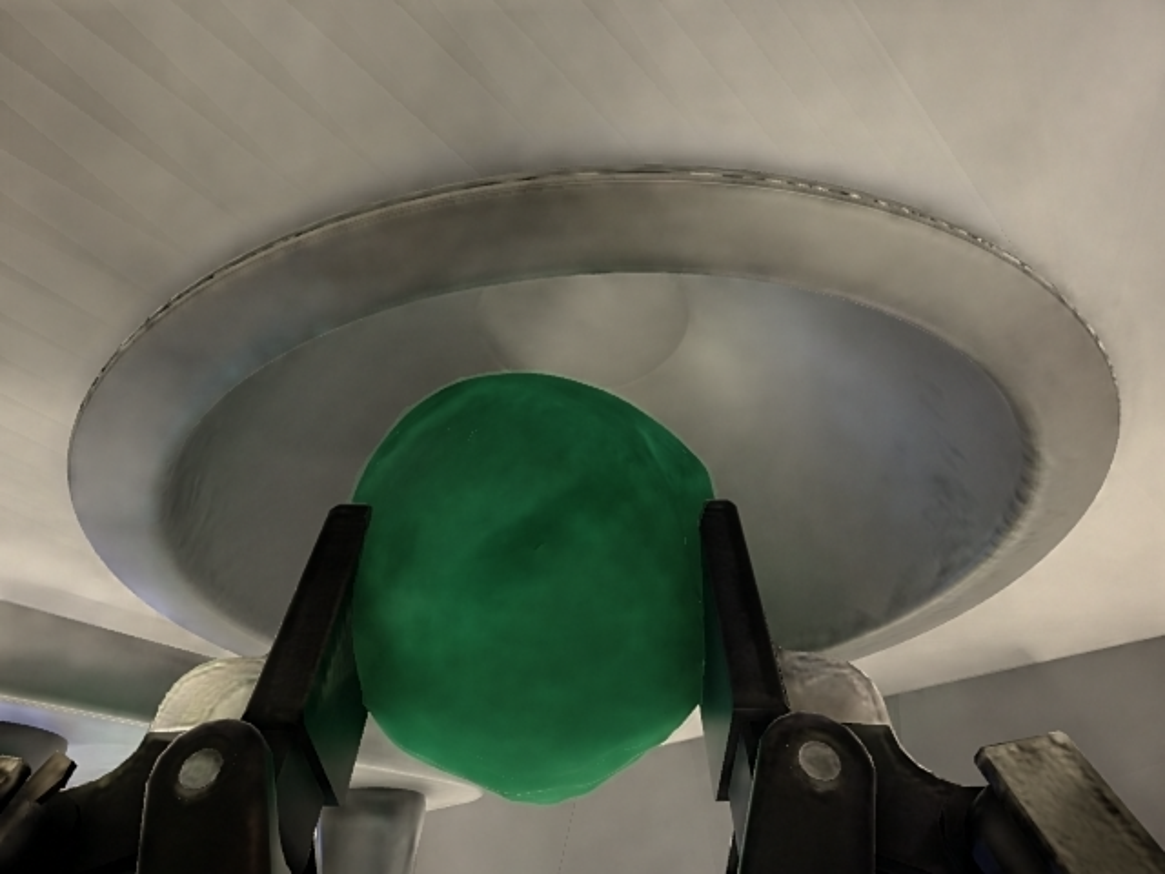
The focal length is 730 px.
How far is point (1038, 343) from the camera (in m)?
0.086
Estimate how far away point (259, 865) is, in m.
0.068
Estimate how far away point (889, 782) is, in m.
0.079
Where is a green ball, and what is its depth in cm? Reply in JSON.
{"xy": [579, 528], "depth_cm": 9.1}
